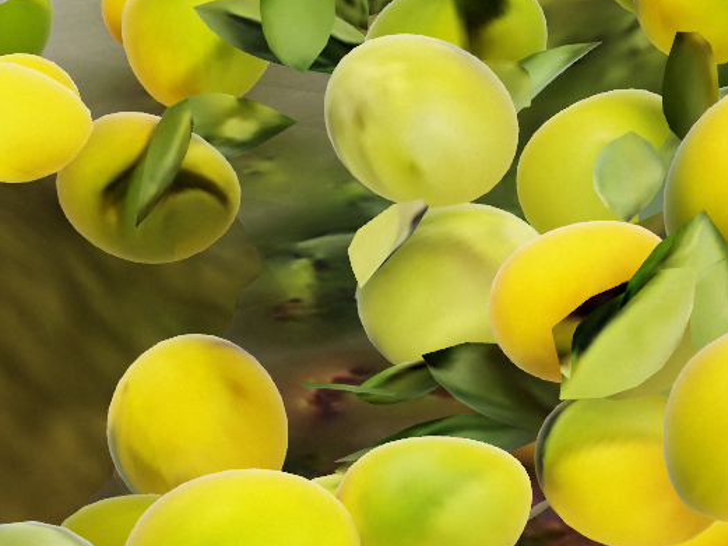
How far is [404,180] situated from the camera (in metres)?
0.657

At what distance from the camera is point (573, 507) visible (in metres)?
0.552

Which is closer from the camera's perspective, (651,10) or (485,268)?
(485,268)

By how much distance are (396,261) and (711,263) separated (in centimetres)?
12.8

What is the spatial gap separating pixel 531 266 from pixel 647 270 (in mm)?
33

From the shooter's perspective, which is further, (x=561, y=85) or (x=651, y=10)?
(x=561, y=85)

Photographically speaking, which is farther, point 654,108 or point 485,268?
point 654,108

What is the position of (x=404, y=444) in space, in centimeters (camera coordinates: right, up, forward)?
(1.0, -4.2, 54.1)

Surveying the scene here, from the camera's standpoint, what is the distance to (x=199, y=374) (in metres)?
0.637

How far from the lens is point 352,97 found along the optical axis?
2.160 ft

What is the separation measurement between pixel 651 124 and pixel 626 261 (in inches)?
5.59

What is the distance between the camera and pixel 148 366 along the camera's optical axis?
0.644 meters

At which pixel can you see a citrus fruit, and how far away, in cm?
[433, 513], 52.8 cm

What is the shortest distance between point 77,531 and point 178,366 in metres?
0.056

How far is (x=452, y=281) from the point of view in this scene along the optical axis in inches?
25.44

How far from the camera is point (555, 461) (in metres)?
0.556

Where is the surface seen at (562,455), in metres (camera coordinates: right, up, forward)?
(0.050, -0.046, 0.554)

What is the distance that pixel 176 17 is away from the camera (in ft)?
3.248
